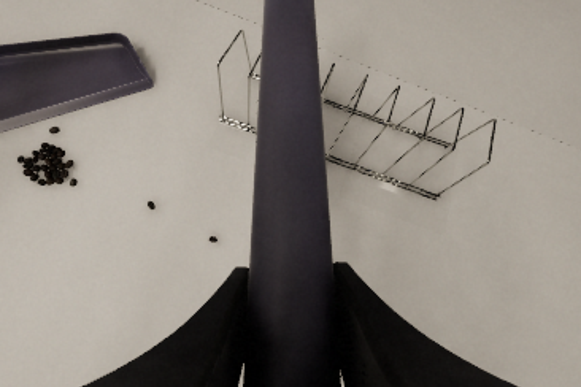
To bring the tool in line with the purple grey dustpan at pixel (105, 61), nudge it left.
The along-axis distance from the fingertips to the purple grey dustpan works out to 332 mm.
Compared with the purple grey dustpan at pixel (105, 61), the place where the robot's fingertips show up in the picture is lower.
